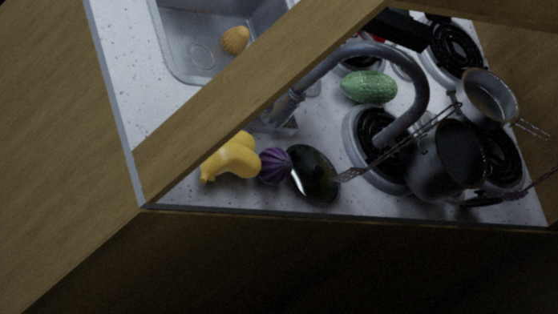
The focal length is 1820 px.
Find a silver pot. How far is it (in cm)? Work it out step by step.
Location: (480, 89)
Edges: (462, 76), (509, 122)
Span in the image = sqrt((509 - 462)**2 + (122 - 76)**2) = 66 px
Physical span ~ 8.8 cm
Distance = focal length * physical span / span in the image = 1820 * 8.8 / 66 = 242.7 cm
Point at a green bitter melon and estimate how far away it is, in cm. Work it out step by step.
Location: (363, 82)
Edges: (365, 103), (371, 70)
Span in the image = sqrt((371 - 365)**2 + (103 - 70)**2) = 34 px
Physical span ~ 4.3 cm
Distance = focal length * physical span / span in the image = 1820 * 4.3 / 34 = 230.2 cm
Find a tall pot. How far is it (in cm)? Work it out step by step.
Location: (430, 171)
Edges: (409, 188), (480, 141)
Span in the image = sqrt((480 - 409)**2 + (188 - 141)**2) = 85 px
Physical span ~ 11.1 cm
Distance = focal length * physical span / span in the image = 1820 * 11.1 / 85 = 237.7 cm
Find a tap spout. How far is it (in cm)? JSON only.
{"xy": [371, 47], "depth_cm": 209.4}
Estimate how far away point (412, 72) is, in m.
2.10
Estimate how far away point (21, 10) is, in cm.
224.2
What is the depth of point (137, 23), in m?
2.16
